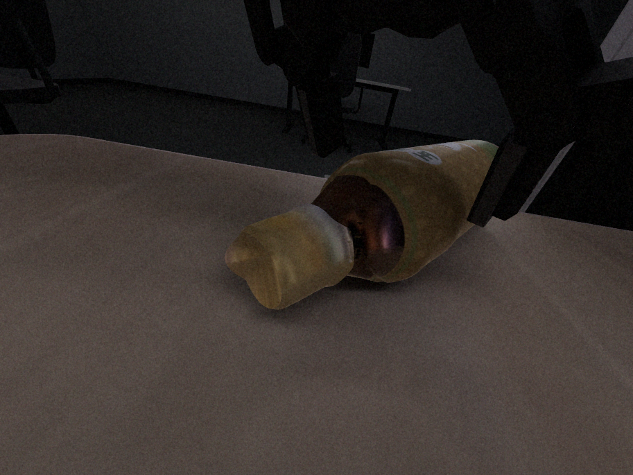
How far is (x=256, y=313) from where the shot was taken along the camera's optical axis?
10.3cm

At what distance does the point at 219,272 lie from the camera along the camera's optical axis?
0.122 meters

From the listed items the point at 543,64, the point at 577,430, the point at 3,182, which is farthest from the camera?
the point at 3,182

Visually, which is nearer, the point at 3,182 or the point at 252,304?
the point at 252,304

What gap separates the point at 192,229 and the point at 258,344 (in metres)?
0.089

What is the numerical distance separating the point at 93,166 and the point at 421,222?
245 mm

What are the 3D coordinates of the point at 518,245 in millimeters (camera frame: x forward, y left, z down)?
(185, -159, 7)

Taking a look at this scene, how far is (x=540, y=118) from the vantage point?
0.197 feet

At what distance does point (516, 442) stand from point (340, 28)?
0.164 metres

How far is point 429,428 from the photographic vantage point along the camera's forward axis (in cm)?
7.4

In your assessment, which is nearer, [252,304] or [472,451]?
[472,451]

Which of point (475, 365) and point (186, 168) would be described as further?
point (186, 168)

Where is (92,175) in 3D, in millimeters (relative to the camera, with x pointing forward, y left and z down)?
(189, 164, -44)

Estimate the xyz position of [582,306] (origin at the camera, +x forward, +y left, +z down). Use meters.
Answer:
(0.133, -0.154, 0.040)

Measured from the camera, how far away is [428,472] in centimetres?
6.5

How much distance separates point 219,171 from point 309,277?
187mm

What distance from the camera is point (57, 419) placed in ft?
0.220

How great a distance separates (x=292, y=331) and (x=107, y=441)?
0.059 metres

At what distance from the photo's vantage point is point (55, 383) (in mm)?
74

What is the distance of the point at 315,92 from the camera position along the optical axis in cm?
12.2

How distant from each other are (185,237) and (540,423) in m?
0.176

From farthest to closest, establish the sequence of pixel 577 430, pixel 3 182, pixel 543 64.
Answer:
pixel 3 182 → pixel 577 430 → pixel 543 64

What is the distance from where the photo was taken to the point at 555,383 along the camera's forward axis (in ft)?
0.300
